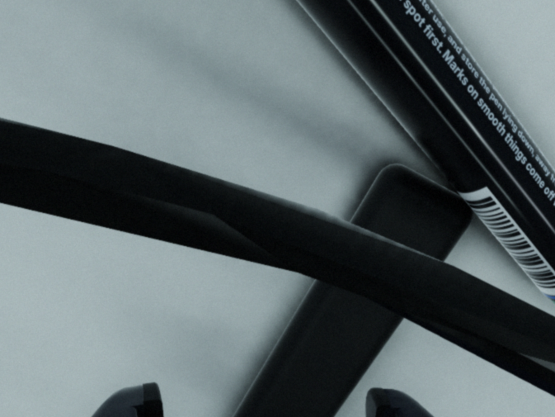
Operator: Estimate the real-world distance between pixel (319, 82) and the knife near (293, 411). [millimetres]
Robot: Estimated: 75 mm.
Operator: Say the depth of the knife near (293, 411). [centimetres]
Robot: Depth: 13.2 cm.
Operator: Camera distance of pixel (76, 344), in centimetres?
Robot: Looks like 13.8 cm.
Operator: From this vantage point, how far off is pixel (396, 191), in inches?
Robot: Pixel (396, 191) sits about 4.4 in away.
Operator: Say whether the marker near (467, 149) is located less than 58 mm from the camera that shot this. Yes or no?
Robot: no
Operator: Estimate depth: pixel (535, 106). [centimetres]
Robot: I'd say 11.5 cm.
